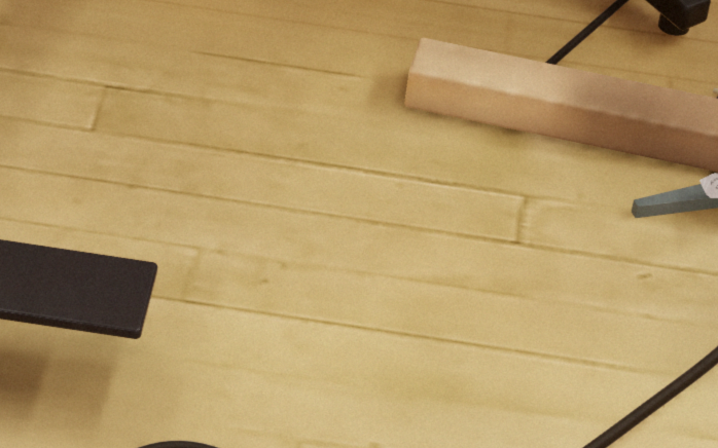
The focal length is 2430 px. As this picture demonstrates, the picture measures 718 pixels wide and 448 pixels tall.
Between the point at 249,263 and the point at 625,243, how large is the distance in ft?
0.912

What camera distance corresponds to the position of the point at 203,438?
157.5cm

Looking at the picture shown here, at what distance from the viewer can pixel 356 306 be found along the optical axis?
1.687 metres

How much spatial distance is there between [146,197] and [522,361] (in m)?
0.302

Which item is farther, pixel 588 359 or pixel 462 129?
pixel 462 129

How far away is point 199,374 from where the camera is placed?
162.0 centimetres

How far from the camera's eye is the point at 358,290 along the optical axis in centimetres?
170.0

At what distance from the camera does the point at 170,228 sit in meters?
1.730

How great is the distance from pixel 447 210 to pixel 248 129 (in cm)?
16.7

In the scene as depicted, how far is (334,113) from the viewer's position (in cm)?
185.3

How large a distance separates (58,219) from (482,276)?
0.997 feet

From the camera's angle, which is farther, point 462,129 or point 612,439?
point 462,129

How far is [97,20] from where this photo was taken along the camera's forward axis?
75.34 inches

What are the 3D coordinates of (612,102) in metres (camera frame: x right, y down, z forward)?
(0.192, -0.092, 1.838)

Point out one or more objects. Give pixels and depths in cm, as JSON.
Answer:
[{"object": "light brown block", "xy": [472, 75], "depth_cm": 184.6}]

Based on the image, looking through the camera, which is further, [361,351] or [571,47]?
[571,47]

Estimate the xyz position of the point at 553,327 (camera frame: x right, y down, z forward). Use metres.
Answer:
(0.135, 0.072, 1.692)

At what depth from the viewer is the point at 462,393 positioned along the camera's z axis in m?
1.632
